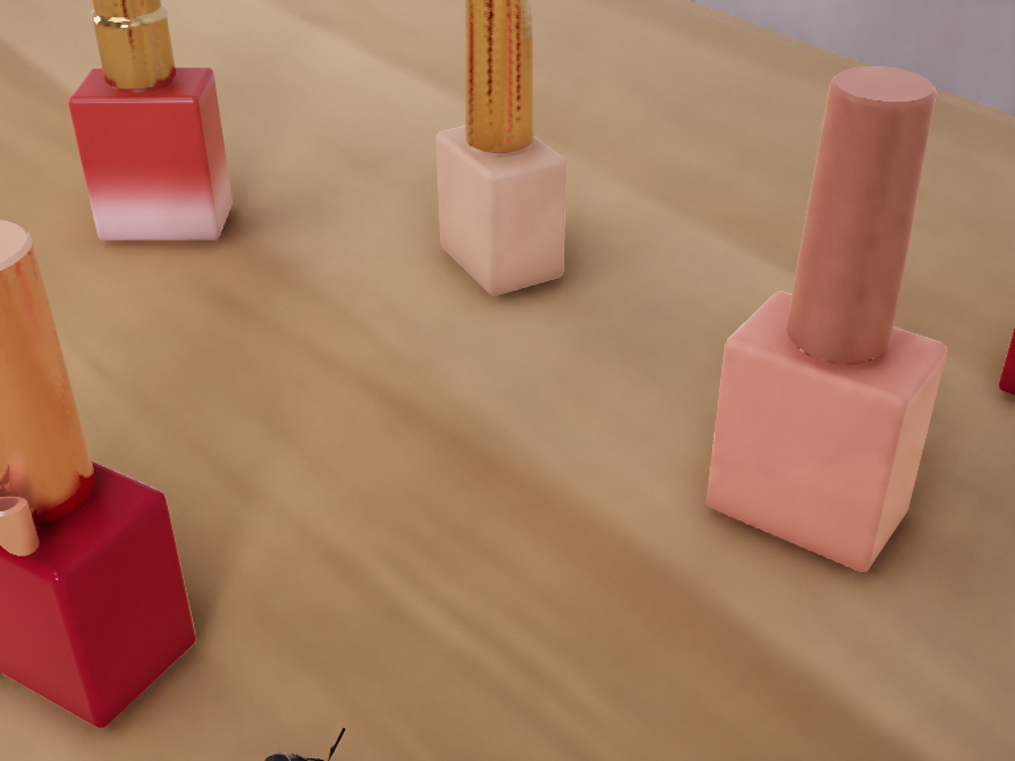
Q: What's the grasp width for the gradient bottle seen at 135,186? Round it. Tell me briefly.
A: Roughly 0.04 m.
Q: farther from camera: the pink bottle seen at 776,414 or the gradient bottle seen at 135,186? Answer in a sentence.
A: That's the gradient bottle.
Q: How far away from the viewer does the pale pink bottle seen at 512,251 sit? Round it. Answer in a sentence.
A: The pale pink bottle seen at 512,251 sits about 0.29 m away.
